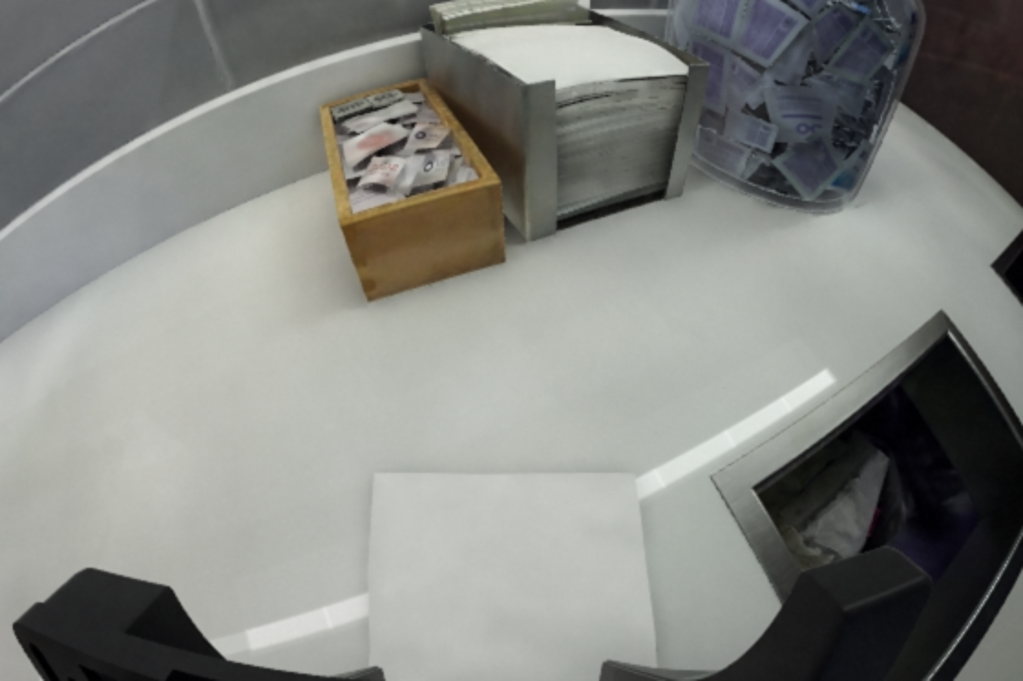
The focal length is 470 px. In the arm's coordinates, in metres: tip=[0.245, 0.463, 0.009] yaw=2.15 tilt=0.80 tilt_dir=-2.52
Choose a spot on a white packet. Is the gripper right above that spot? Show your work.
White packet: at (353, 148)
Where the gripper would land: (496, 672)
Gap right in the picture ≈ -0.078 m
Gap up in the picture ≈ 0.279 m
Picture right, in the arm's axes = (cos(yaw), sin(yaw)) = (cos(2.15), sin(2.15)) = (-0.547, 0.837)
Picture up, in the arm's axes = (-sin(yaw), cos(yaw)) = (-0.837, -0.547)
Move = gap right · picture right + gap up · picture up = -0.078 · (-0.547, 0.837) + 0.279 · (-0.837, -0.547) = (-0.191, -0.218) m
Goal = tip + move = (0.245, 0.463) + (-0.191, -0.218) = (0.054, 0.245) m
Length of the move = √((-0.191)² + (-0.218)²) = 0.290 m
Lined up (within 0.02 m)? 0.290 ≥ 0.02, so no
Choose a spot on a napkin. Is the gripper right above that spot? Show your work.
Napkin: at (561, 53)
Where the gripper would land: (496, 672)
Gap right in the picture ≈ 0.056 m
Gap up in the picture ≈ 0.309 m
Picture right, in the arm's axes = (cos(yaw), sin(yaw)) = (cos(2.15), sin(2.15)) = (-0.547, 0.837)
Picture up, in the arm's axes = (-sin(yaw), cos(yaw)) = (-0.837, -0.547)
Move = gap right · picture right + gap up · picture up = 0.056 · (-0.547, 0.837) + 0.309 · (-0.837, -0.547) = (-0.289, -0.122) m
Goal = tip + move = (0.245, 0.463) + (-0.289, -0.122) = (-0.044, 0.341) m
Length of the move = √((-0.289)² + (-0.122)²) = 0.314 m
Lined up (within 0.02 m)? 0.314 ≥ 0.02, so no
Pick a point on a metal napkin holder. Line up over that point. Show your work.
Metal napkin holder: at (525, 125)
Where the gripper would land: (496, 672)
Gap right in the picture ≈ 0.026 m
Gap up in the picture ≈ 0.243 m
Picture right, in the arm's axes = (cos(yaw), sin(yaw)) = (cos(2.15), sin(2.15)) = (-0.547, 0.837)
Picture up, in the arm's axes = (-sin(yaw), cos(yaw)) = (-0.837, -0.547)
Move = gap right · picture right + gap up · picture up = 0.026 · (-0.547, 0.837) + 0.243 · (-0.837, -0.547) = (-0.218, -0.111) m
Goal = tip + move = (0.245, 0.463) + (-0.218, -0.111) = (0.027, 0.352) m
Length of the move = √((-0.218)² + (-0.111)²) = 0.245 m
Lined up before moving (within 0.02 m)? 0.245 ≥ 0.02, so no
